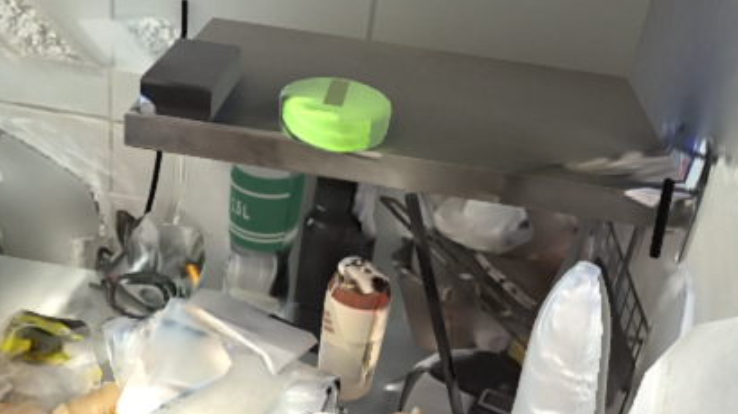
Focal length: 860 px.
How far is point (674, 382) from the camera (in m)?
0.49
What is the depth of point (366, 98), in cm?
72.0
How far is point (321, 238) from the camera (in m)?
1.00
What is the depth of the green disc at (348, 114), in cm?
71.3
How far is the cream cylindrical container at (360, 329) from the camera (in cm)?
95.7
